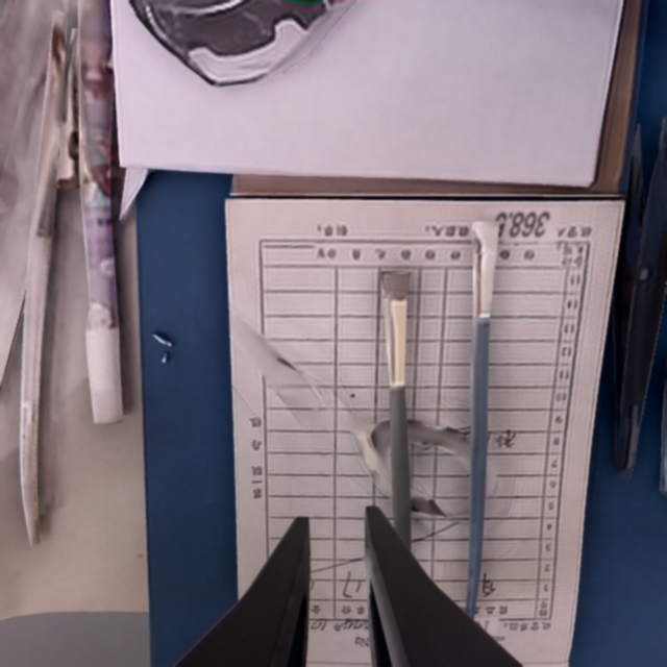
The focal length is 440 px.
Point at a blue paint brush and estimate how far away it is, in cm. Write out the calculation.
Position in the image: (482, 309)
Edge pixels: (479, 576), (485, 221)
Span in the image = sqrt((485 - 479)**2 + (576 - 221)**2) = 355 px
True span ~ 12.1 cm
Depth = focal length * true span / span in the image = 440 * 12.1 / 355 = 15.0 cm
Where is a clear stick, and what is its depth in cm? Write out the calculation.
Position in the image: (40, 242)
Edge pixels: (27, 525), (53, 14)
Span in the image = sqrt((53 - 27)**2 + (525 - 14)**2) = 512 px
True span ~ 17.2 cm
Depth = focal length * true span / span in the image = 440 * 17.2 / 512 = 14.8 cm
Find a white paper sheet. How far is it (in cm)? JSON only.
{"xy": [137, 181], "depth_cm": 14.2}
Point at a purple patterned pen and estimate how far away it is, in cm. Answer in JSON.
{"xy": [99, 232], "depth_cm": 14.3}
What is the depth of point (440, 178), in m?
0.139
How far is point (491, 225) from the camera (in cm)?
13.5
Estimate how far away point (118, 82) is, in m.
0.134
